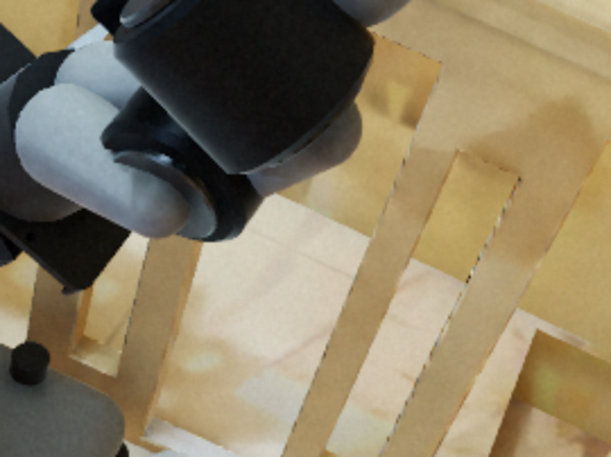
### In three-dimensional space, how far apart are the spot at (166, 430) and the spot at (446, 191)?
around 0.53 metres

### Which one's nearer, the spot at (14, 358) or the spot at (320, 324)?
the spot at (14, 358)

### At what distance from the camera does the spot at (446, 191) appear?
around 1.93 metres

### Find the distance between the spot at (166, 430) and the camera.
around 1.69 metres

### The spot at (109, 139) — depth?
around 0.47 metres

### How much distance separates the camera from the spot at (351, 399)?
around 1.82 metres

